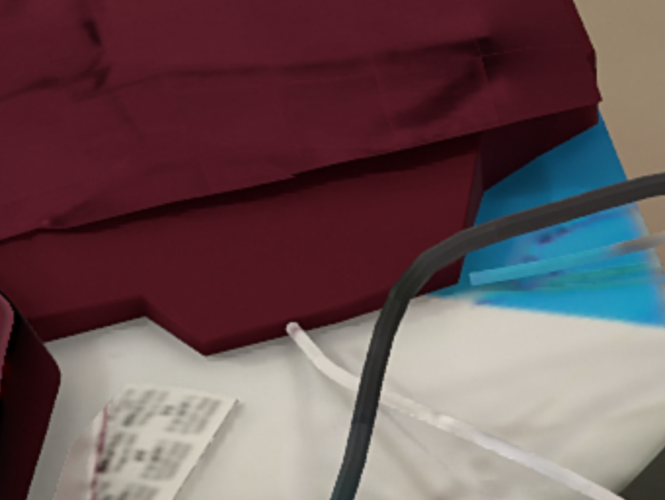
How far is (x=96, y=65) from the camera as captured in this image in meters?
0.93

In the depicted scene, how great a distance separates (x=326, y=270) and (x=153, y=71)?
0.355 ft

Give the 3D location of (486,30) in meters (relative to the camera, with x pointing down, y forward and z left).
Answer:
(-0.065, 0.905, -0.046)

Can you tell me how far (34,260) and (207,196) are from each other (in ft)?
0.17

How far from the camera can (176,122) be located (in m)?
0.89

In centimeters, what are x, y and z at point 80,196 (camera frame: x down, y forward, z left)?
(-1.5, 87.2, 7.2)

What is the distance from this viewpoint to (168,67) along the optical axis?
0.92 meters

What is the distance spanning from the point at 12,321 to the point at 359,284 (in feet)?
0.32

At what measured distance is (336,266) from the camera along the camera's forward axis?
0.85m

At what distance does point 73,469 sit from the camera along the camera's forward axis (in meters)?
0.79

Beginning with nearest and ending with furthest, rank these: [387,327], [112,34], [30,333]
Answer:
1. [387,327]
2. [30,333]
3. [112,34]

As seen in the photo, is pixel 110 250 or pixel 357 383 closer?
pixel 357 383

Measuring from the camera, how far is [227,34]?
3.050 feet

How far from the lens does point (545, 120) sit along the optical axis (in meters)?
0.89

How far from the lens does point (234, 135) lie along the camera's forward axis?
0.88m

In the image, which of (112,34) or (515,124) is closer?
(515,124)
